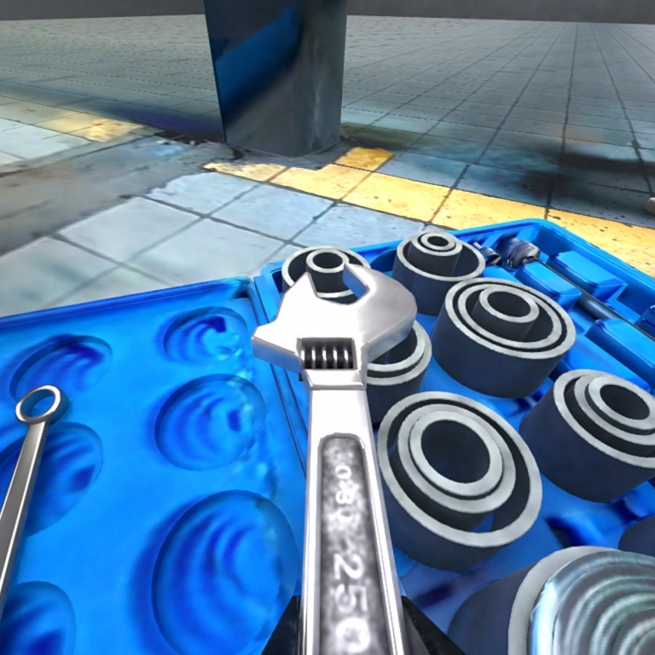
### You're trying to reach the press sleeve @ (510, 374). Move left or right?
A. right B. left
A.

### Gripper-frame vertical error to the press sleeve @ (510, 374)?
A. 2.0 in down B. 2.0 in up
B.

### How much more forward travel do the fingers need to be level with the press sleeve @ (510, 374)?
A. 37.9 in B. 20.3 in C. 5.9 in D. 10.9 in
C.

